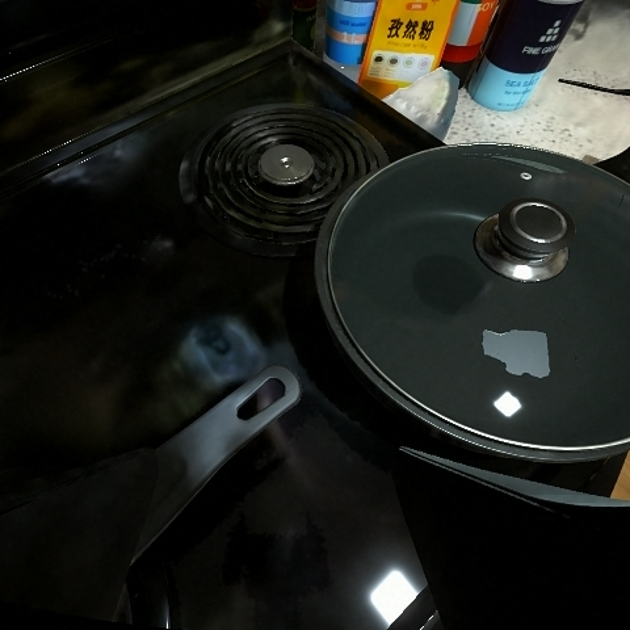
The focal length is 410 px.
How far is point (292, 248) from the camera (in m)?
0.401
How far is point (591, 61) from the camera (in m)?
0.638
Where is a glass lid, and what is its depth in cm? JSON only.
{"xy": [561, 246], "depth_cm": 25.4}
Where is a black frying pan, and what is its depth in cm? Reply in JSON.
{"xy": [340, 340], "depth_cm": 27.4}
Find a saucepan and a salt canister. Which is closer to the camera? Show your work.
Saucepan: pixel (173, 482), depth ≈ 21.5 cm
Salt canister: pixel (536, 43), depth ≈ 50.4 cm
Comparison: 21.5 < 50.4
Answer: saucepan
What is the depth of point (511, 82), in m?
0.547
